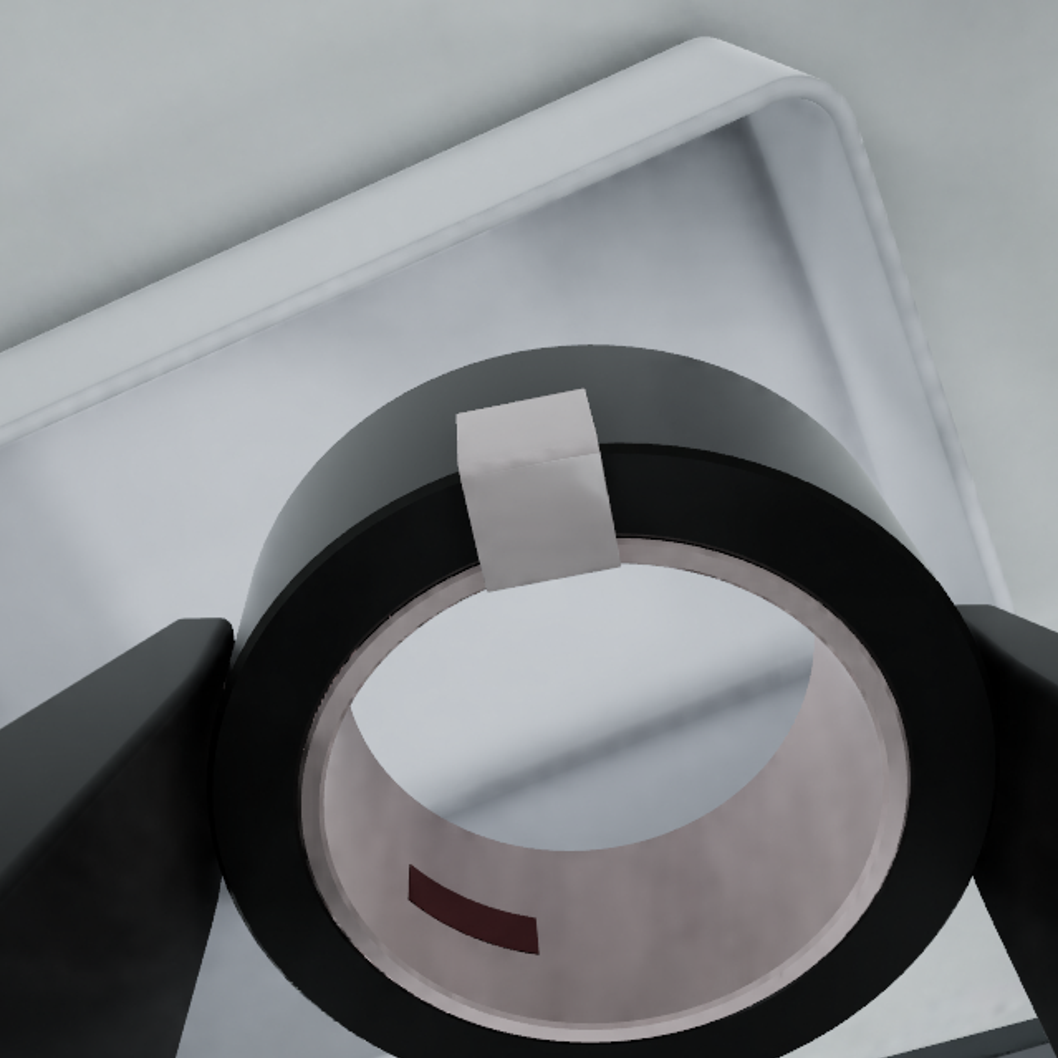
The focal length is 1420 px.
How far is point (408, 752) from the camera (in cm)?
24.1
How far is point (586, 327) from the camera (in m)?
0.21
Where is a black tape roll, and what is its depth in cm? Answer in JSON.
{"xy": [740, 490], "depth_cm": 8.7}
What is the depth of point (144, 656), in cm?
9.9
